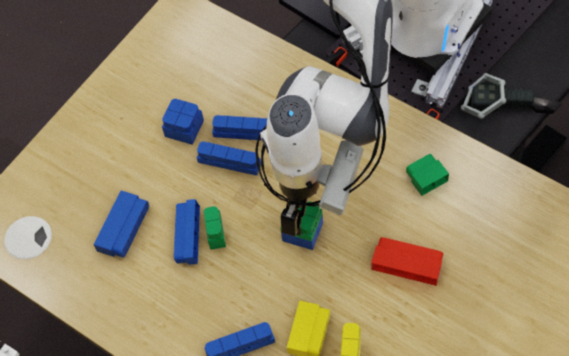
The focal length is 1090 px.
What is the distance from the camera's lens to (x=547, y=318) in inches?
78.55

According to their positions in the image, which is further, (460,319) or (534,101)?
(534,101)

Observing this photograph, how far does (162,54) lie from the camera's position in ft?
7.707

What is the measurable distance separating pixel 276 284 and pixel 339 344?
0.557ft

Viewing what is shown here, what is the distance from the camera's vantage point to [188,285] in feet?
6.814

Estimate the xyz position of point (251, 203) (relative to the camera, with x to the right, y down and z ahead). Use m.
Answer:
(-0.066, 0.050, 2.155)

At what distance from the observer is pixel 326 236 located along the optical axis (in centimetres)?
210.8

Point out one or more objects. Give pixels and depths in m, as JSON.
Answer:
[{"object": "red block", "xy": [428, 262], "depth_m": 2.031}, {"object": "wide blue block", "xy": [132, 217], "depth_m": 2.123}, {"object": "blue narrow block", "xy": [227, 159], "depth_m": 2.165}, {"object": "white disc", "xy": [17, 246], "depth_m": 2.140}, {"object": "yellow block", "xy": [311, 325], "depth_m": 1.986}, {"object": "green block", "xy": [421, 175], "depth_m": 2.123}]

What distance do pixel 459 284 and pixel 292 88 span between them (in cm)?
52.0

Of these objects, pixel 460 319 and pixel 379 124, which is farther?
pixel 460 319

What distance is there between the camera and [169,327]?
203.6 centimetres

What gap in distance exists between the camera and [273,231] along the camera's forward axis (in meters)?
2.121

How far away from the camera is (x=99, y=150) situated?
88.17 inches

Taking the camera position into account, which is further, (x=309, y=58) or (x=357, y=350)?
(x=309, y=58)

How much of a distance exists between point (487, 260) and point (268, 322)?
428mm

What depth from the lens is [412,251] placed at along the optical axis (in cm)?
204.7

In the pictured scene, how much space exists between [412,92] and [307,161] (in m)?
0.585

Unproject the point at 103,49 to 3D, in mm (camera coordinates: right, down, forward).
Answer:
(-554, -393, 3344)
